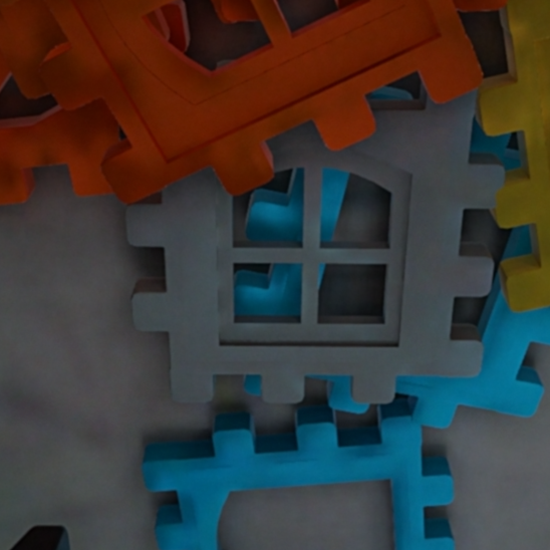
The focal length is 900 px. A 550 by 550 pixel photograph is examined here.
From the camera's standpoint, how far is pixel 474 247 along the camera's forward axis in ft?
0.441

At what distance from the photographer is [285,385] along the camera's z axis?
0.467 feet

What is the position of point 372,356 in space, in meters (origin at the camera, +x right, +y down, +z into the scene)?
(0.015, 0.013, 0.140)

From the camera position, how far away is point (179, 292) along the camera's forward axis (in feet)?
0.442

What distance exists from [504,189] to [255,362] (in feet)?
0.151

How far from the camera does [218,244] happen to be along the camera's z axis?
0.132 metres

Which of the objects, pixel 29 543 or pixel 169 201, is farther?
pixel 169 201

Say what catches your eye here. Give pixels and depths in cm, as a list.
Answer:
- blue frame tile (195, 514): 16.2 cm
- grey tile (299, 346): 13.9 cm

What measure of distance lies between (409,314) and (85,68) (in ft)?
0.198

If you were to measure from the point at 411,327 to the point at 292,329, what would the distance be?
0.018 metres

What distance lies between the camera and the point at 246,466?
157 millimetres

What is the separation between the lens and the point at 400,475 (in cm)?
15.8

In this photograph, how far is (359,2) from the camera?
108 millimetres

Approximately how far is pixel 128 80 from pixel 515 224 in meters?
0.058

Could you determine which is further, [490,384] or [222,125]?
[490,384]

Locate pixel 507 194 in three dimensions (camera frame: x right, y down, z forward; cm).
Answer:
(3.3, -1.1, 12.7)

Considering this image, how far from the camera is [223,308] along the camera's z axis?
0.137 m

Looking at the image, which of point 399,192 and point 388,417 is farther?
point 388,417
